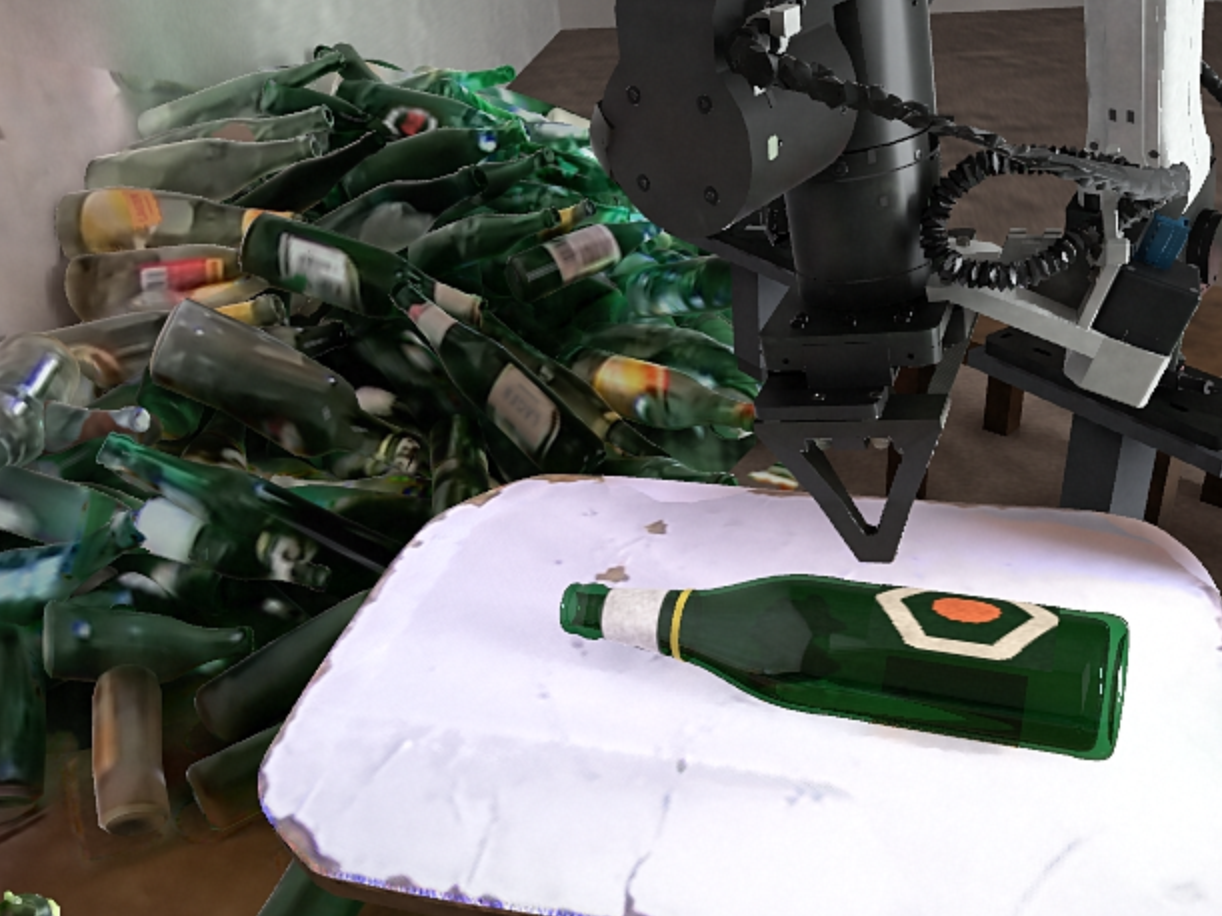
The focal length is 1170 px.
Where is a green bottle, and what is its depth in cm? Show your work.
Location: (1047, 691)
Edge pixels: (560, 615), (1125, 690)
Apparent size = √((1125 - 560)² + (690 - 615)²) = 570 px
Actual size ≈ 26.6 cm
Depth = focal length × actual size / apparent size = 1170 × 26.6 / 570 = 54.6 cm
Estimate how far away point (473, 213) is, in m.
1.35
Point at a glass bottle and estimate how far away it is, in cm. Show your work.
Location: (279, 383)
Edge pixels: (160, 332), (411, 460)
Apparent size = √((411 - 160)² + (460 - 332)²) = 282 px
Actual size ≈ 24.8 cm
Depth = focal length × actual size / apparent size = 1170 × 24.8 / 282 = 102.9 cm
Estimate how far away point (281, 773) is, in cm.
55.7
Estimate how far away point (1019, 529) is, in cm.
68.7
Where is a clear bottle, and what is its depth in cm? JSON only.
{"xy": [13, 427], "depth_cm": 97.0}
